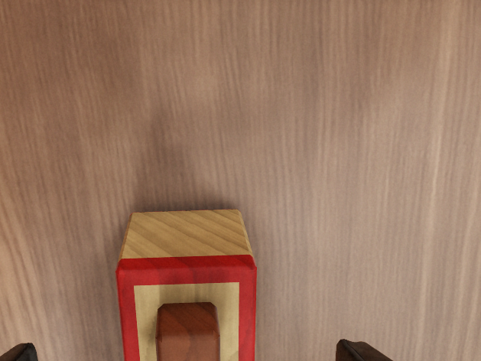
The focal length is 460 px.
The remaining forward travel before the fingers are even with the spot at <21, 289> is 4.6 centimetres.
The gripper is lined up with the spot at <466, 225> once it moves 8.1 centimetres right and 0.8 centimetres up.
Measured at the fingertips, my distance to the spot at <264, 104> is 6.8 centimetres.
Along the tool axis, the spot at <466, 225> sits beyond the tool tip by 4.9 centimetres.
The side-to-side move that centers the gripper on the spot at <21, 289> is 5.1 centimetres left.
